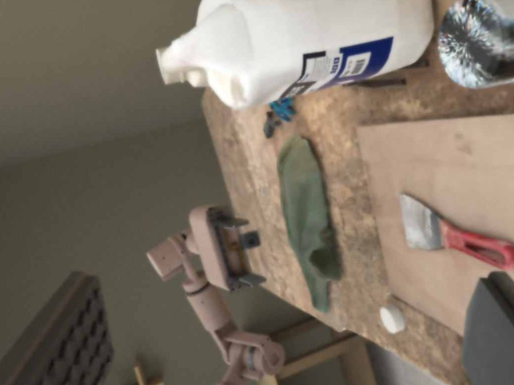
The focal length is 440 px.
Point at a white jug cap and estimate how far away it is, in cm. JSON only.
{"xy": [392, 321], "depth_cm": 74.3}
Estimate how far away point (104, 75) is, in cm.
177.3
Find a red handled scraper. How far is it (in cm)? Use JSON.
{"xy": [435, 228], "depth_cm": 55.8}
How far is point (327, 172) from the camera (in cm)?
87.8
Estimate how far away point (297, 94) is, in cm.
52.0
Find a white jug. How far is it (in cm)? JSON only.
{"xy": [263, 64], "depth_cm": 41.0}
